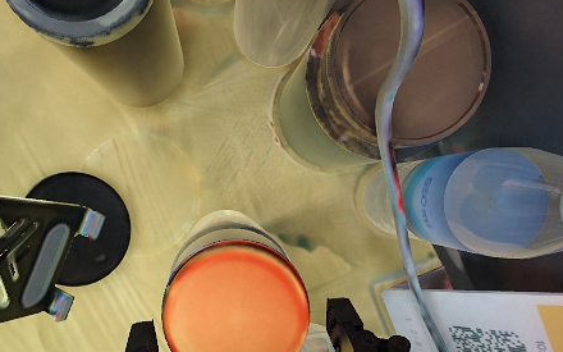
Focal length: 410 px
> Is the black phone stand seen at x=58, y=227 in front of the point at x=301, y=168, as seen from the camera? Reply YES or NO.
YES
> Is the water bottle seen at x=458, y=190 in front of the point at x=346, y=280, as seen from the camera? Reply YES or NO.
YES
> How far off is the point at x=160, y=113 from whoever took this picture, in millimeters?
around 351 millimeters
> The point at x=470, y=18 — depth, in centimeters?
around 24.1 centimeters
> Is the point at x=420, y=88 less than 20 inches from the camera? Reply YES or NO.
YES
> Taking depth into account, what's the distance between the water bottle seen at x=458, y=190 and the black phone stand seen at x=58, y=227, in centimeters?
around 22.2 centimeters
